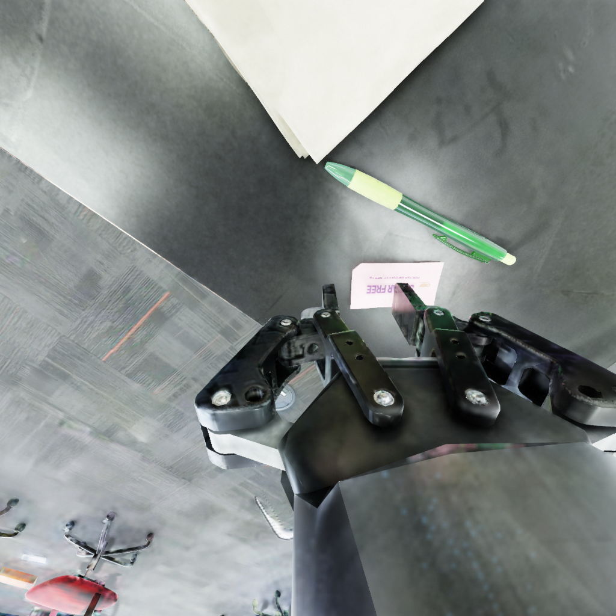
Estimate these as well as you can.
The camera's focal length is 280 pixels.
- the green pen at pixel (437, 222) gripper-relative location (cm; count right and up and forward as positive): (+4.4, +4.3, +1.5)
- horizontal and vertical end effector correction for the surface at (270, 243) (cm; count right and up as positive): (-6.0, +2.7)
- the surface at (110, 143) offset from the fingertips along pointing direction (cm): 2.7
- wrist-cam TCP alignment to the surface at (269, 3) (cm; count right and up as positive): (-5.2, +14.0)
